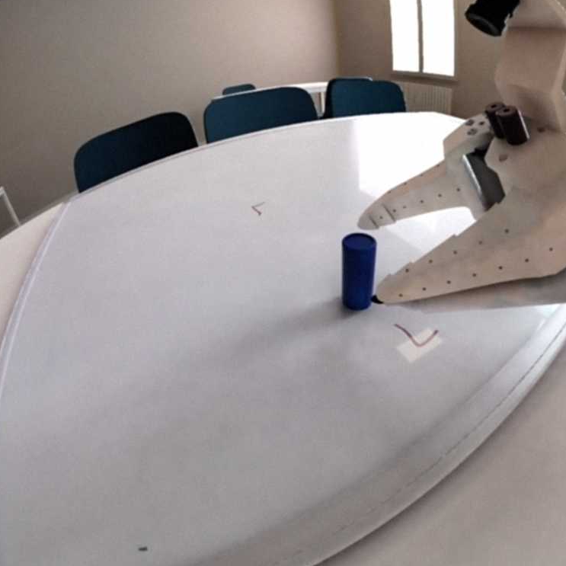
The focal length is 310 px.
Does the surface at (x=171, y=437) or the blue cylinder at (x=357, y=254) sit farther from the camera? The blue cylinder at (x=357, y=254)
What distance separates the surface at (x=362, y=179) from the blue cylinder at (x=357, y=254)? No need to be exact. 8 inches
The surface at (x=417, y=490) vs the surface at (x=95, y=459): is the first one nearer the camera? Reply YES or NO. YES
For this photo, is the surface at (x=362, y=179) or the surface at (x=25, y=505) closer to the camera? The surface at (x=25, y=505)
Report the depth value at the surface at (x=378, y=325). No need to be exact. 6 inches
